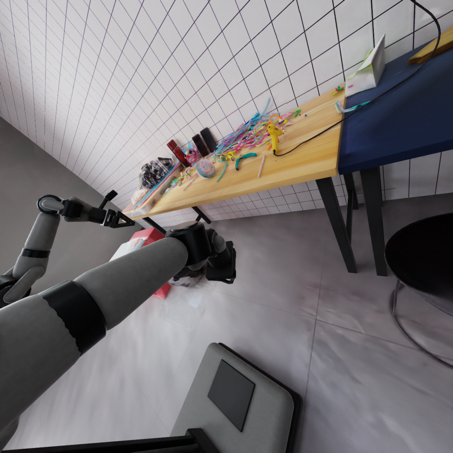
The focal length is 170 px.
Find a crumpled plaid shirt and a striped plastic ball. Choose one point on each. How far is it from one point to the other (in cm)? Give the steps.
Crumpled plaid shirt: pixel (159, 165), depth ~ 142.8 cm
Striped plastic ball: pixel (203, 168), depth ~ 91.0 cm
Offset across the image ~ 48.1 cm
Depth offset = 142.8 - 91.0 = 51.8 cm
Distance = sqrt(offset across the image**2 + depth offset**2) = sqrt(48.1**2 + 51.8**2) = 70.7 cm
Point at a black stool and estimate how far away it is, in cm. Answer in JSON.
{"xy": [425, 261], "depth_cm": 44.1}
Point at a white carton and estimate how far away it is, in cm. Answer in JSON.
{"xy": [373, 68], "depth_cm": 56.7}
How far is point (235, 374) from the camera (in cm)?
75.9
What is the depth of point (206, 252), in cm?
27.1
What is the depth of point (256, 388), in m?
0.690
